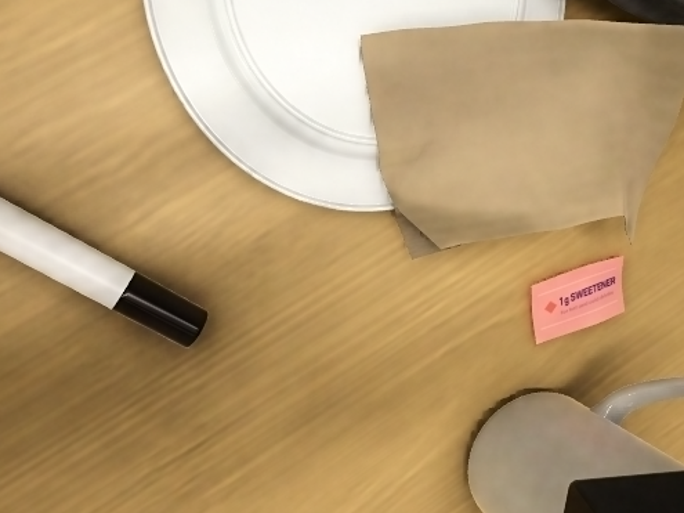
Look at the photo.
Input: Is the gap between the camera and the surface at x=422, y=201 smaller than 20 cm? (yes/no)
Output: no
